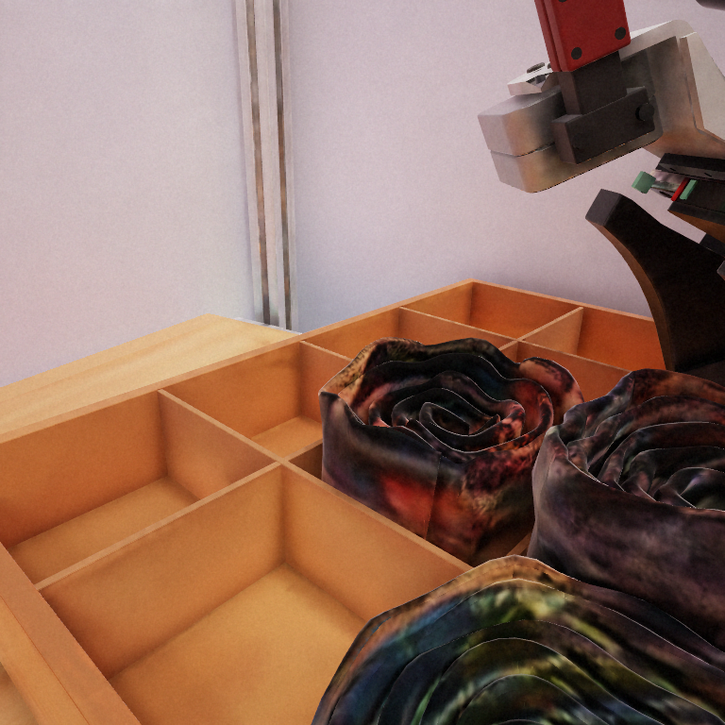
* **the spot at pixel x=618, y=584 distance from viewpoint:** 129 millimeters.
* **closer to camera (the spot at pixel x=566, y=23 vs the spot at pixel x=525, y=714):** The spot at pixel x=525, y=714.
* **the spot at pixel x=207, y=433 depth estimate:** 238 millimeters.
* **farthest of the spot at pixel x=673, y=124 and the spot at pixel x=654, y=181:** The spot at pixel x=654, y=181.
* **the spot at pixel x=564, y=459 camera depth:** 138 millimeters.
